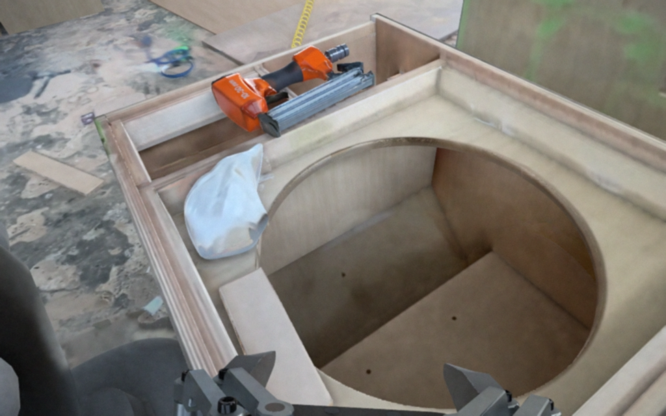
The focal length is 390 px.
Range to the point at (268, 63) in inches? Number only.
Answer:
29.1
Taking the white plastic bag seen at (215, 199) as the reference, how far behind it is the orange nail gun seen at (238, 104) in depth in inches? Number only.
Answer:
3.5
What's the as-the-crow-flies distance from the loose wooden strip seen at (87, 180) to the orange nail gun seen at (238, 104) in inches? Number only.
Answer:
58.0
Going by depth from the camera, is the loose wooden strip seen at (87, 180) the nearer one relative to the point at (19, 305)? Answer yes or no.
Answer:
no
Any idea how far the point at (335, 123) is from the white plastic bag seen at (215, 199) in inches? Number only.
Answer:
9.4
Range to the point at (57, 377) in inches? Number only.
Answer:
18.3
Out of the point at (211, 202) and the point at (108, 117), which one is the farther away?
Answer:
point at (108, 117)
Is it the point at (243, 237) or the point at (335, 123) that's closer to the camera?
Answer:
point at (243, 237)
